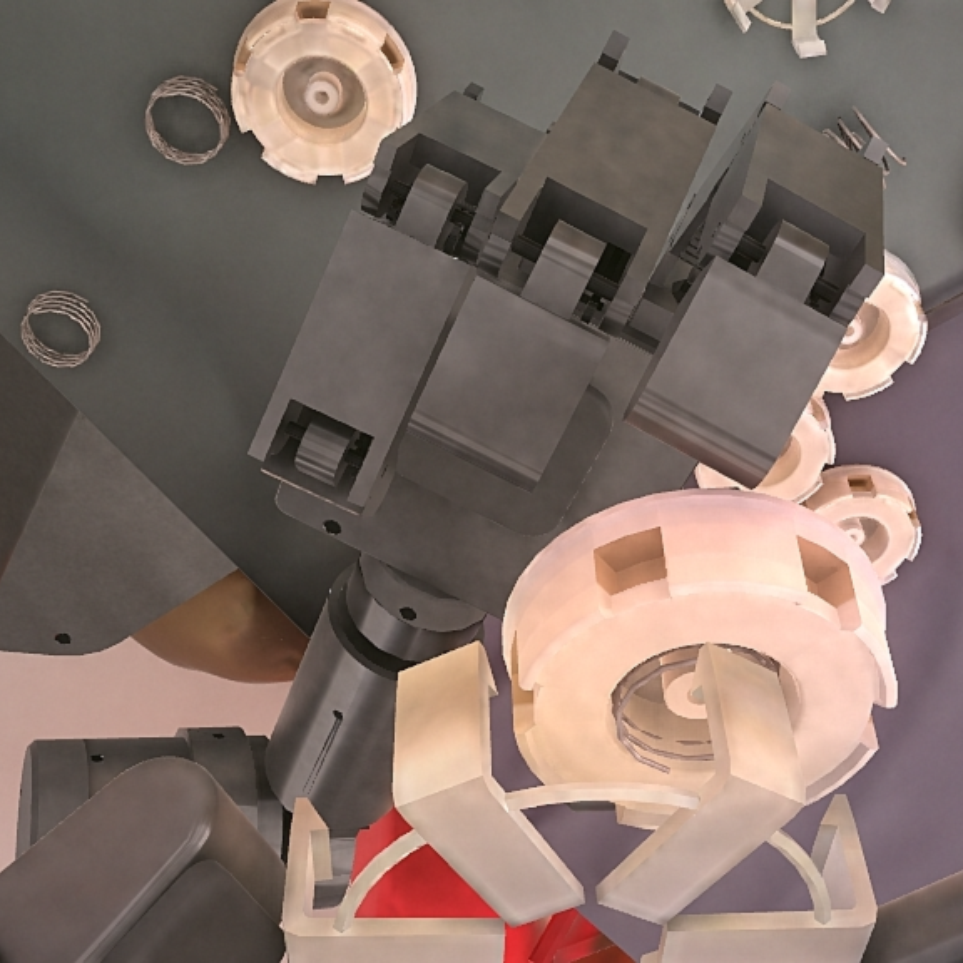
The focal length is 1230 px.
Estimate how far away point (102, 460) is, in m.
0.86
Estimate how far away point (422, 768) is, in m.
0.11
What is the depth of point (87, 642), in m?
0.96
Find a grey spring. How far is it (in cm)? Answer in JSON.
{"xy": [157, 92], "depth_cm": 43.4}
